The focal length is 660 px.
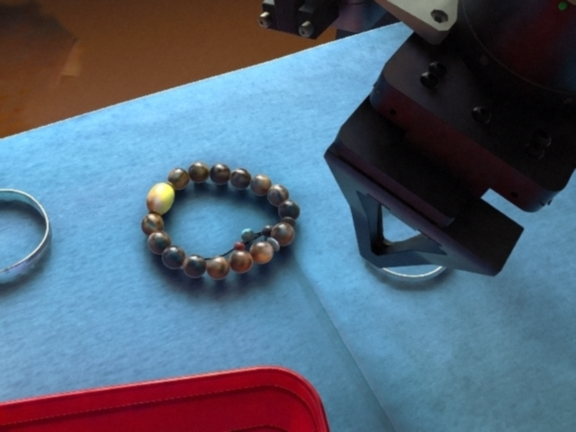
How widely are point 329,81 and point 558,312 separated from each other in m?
0.183

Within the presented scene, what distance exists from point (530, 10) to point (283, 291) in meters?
0.172

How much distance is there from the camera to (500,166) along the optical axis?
0.197 metres

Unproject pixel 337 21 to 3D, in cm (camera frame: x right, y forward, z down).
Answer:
(1.8, 24.8, -7.3)

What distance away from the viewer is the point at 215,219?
333mm

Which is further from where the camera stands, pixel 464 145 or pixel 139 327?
pixel 139 327

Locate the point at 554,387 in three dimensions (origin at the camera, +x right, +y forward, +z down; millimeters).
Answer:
(117, 291, 75)

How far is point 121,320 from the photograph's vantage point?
0.298m

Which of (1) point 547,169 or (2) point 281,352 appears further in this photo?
(2) point 281,352

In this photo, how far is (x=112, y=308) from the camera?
0.301 metres

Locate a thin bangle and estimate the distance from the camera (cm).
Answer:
(433, 274), 31.6 cm

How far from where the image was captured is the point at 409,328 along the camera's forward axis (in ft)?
0.996

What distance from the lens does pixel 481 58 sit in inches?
8.05

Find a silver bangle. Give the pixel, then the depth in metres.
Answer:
(37,255), 0.309 metres

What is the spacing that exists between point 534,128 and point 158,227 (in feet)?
0.594

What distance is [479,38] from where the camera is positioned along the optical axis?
203 mm

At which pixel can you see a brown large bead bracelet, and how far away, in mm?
[265,249], 310 mm

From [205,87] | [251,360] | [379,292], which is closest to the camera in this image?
[251,360]

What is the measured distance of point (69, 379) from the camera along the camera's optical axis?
28.1 centimetres
